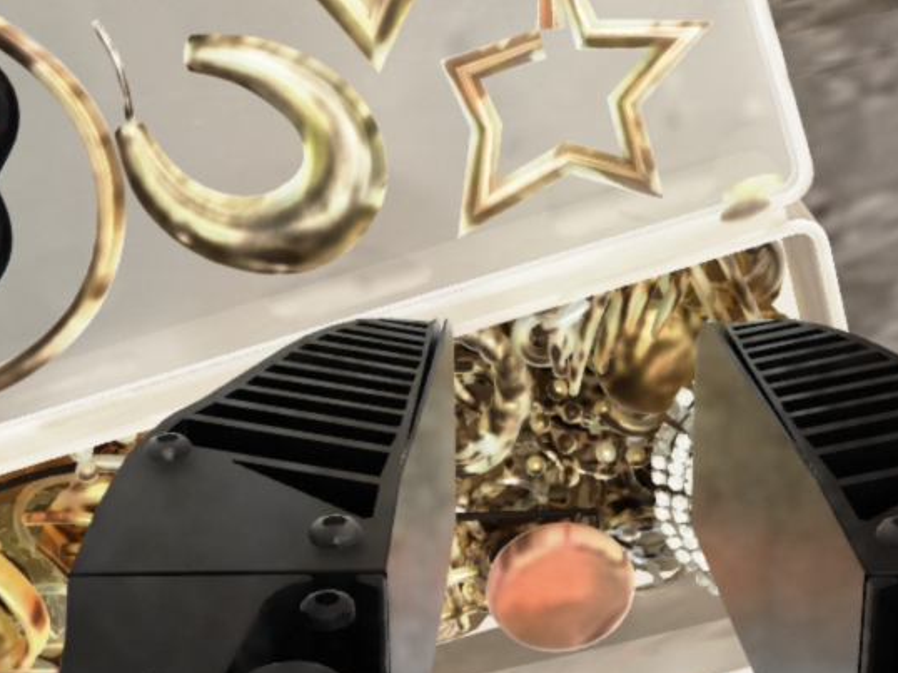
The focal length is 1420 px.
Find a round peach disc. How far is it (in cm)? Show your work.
Position in the image: (565, 565)
Endpoints: (485, 586), (635, 586)
Size in the image = 635 - 485 = 150 px
Actual size ≈ 2.3 cm
Distance = focal length · actual size / size in the image = 1420 · 2.3 / 150 = 21.8 cm
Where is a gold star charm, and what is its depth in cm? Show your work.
Position in the image: (626, 111)
Endpoints: (466, 51), (657, 175)
Size in the image = √((657 - 466)² + (175 - 51)²) = 228 px
Actual size ≈ 2.9 cm
Distance = focal length · actual size / size in the image = 1420 · 2.9 / 228 = 18.1 cm
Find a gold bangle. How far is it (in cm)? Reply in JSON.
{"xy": [35, 60], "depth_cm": 17.6}
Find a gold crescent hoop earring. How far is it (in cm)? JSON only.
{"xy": [269, 237], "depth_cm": 17.8}
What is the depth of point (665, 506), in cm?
20.9
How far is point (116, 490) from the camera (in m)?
0.111
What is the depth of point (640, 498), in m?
0.219
